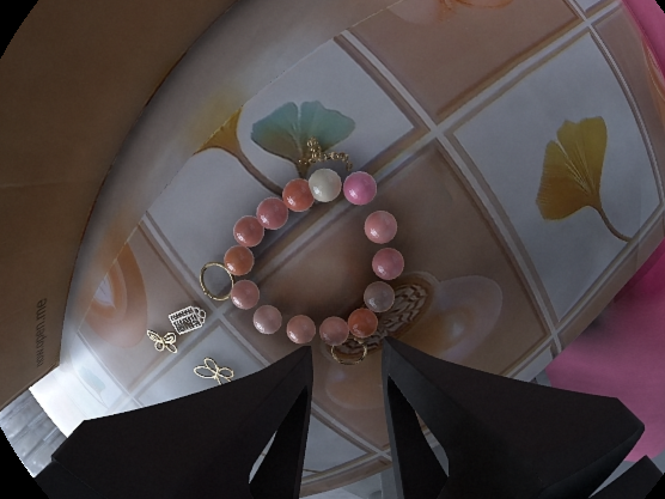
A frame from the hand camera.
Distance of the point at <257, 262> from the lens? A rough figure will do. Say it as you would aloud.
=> nine centimetres
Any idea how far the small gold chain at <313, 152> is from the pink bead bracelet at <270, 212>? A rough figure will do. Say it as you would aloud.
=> two centimetres
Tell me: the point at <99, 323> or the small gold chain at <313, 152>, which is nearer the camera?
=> the small gold chain at <313, 152>
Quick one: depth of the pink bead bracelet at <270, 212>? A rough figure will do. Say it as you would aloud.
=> seven centimetres
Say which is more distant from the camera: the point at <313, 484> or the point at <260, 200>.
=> the point at <313, 484>
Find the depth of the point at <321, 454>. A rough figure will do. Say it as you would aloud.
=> eleven centimetres
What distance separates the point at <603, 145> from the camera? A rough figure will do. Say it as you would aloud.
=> seven centimetres
